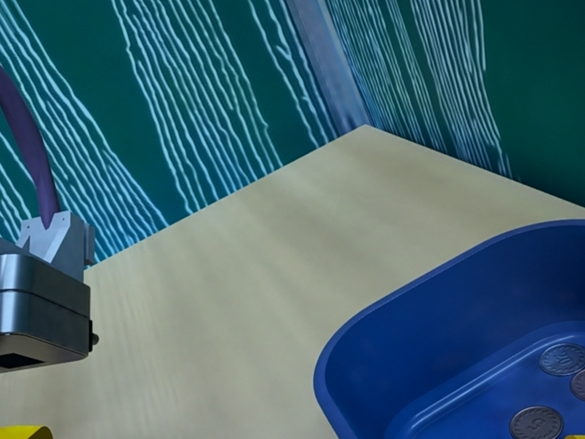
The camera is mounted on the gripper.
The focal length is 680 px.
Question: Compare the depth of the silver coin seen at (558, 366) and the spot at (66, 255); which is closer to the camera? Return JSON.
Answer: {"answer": "spot at (66, 255)"}

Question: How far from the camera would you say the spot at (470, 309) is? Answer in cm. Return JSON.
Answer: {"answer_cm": 35.1}

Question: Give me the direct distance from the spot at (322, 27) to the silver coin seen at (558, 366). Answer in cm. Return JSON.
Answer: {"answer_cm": 56.8}

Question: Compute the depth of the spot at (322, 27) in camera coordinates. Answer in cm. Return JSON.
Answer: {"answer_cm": 81.2}

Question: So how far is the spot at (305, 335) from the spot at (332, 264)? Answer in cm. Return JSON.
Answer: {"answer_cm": 8.8}

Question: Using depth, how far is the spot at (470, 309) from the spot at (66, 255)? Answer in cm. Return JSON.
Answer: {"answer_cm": 21.0}

